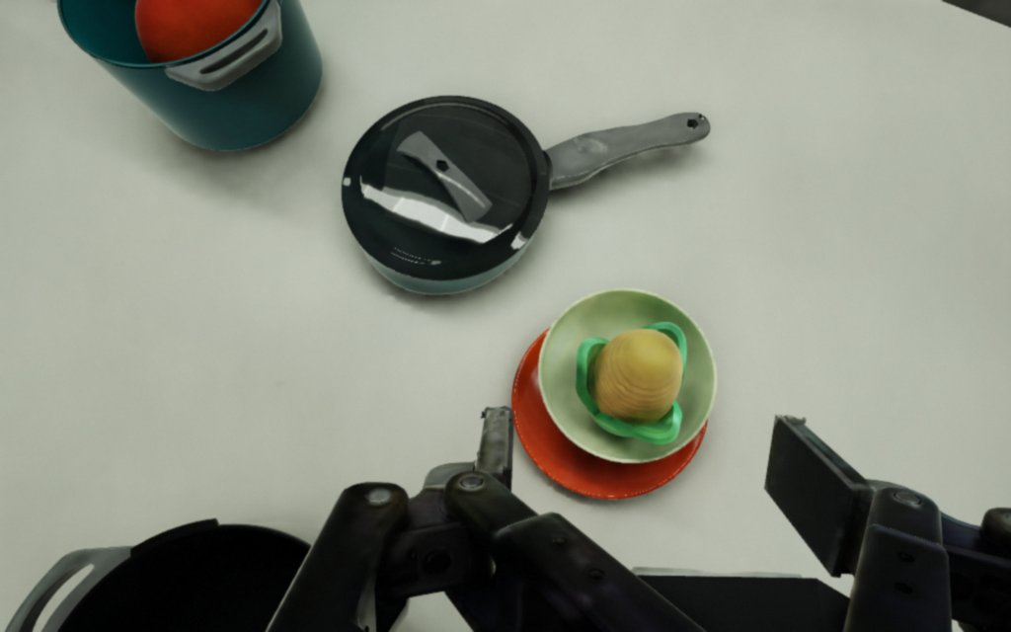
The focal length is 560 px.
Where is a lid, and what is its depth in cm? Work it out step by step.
Pixel: (470, 154)
Endpoints: (341, 188), (548, 188)
Apparent size = 548 - 341 = 207 px
True size: about 11.3 cm
Distance = focal length * true size / apparent size = 560 * 11.3 / 207 = 30.6 cm
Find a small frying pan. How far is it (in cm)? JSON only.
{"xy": [562, 158], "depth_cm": 32.0}
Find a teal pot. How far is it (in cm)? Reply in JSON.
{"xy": [218, 100], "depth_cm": 30.2}
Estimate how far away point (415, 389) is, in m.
0.305
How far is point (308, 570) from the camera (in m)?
0.091
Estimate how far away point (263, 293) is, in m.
0.324
